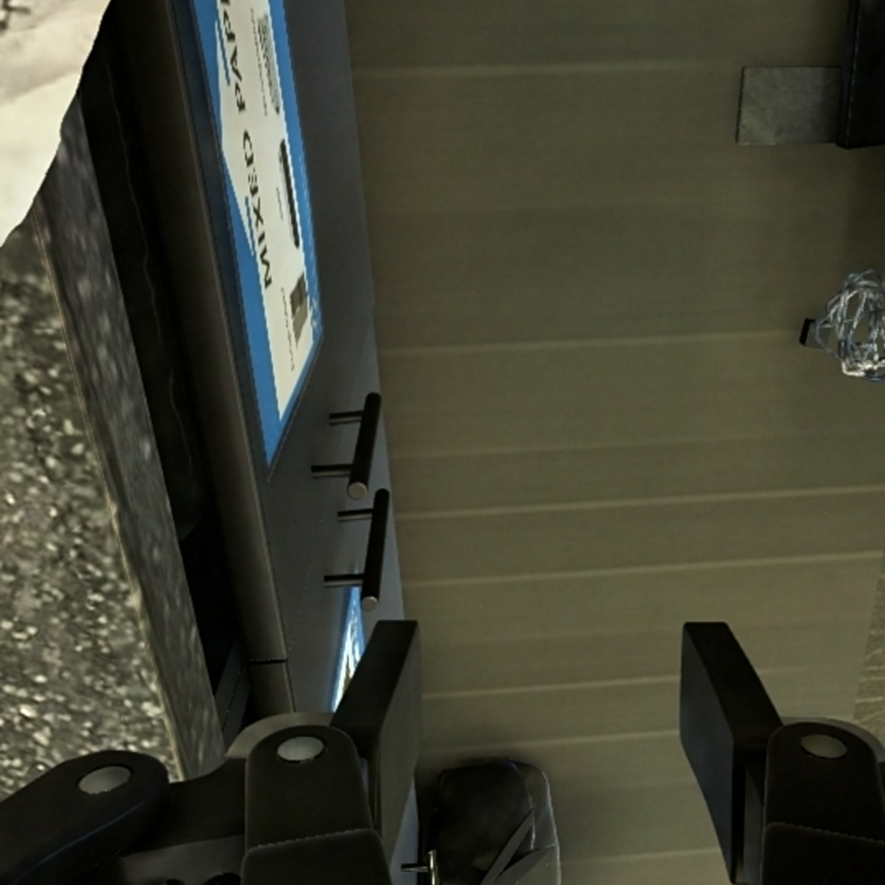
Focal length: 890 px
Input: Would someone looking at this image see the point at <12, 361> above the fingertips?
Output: Yes.
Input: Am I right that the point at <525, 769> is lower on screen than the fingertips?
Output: Yes.
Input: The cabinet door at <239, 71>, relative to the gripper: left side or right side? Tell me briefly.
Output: Should be left.
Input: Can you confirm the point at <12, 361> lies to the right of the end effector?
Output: No
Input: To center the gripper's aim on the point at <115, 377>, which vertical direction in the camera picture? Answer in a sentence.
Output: Camera frame says up.
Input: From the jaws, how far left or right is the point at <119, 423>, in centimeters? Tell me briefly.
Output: About 9.8 cm to the left, I think.
